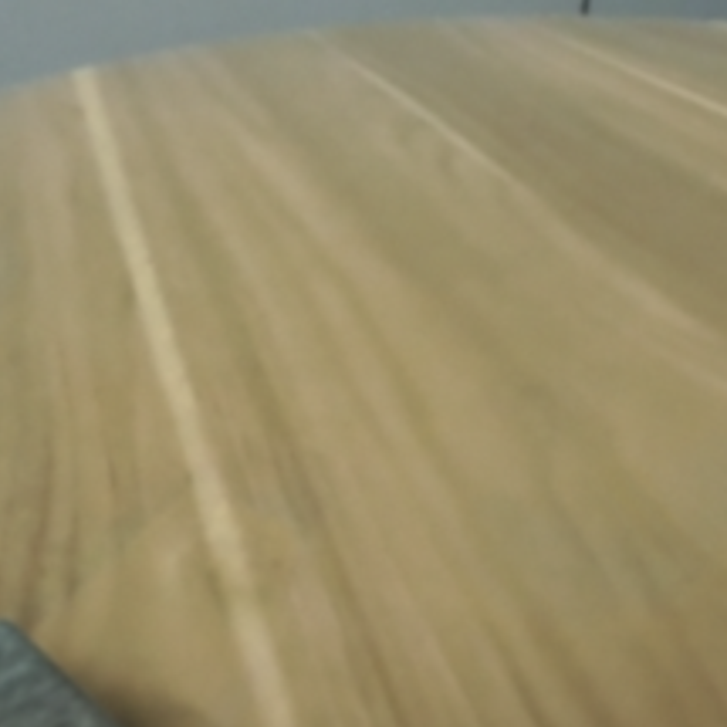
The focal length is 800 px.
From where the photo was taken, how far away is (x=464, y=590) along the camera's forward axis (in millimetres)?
187

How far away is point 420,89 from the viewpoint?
489 mm

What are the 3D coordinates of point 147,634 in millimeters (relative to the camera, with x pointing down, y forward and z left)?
(57, 183, 45)

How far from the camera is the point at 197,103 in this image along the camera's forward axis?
473mm

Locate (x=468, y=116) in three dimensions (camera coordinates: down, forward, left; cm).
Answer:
(-14.3, 44.7, -6.2)

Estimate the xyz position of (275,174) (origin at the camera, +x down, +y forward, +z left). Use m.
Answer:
(-0.092, 0.385, 0.040)

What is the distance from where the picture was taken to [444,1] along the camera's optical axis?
0.940m

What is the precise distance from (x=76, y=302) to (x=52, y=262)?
0.035 metres

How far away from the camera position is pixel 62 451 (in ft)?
0.762

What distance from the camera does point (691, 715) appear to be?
15.9cm

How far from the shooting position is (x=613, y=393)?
0.240m

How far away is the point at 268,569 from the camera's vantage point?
0.195m

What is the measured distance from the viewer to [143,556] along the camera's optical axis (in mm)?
201
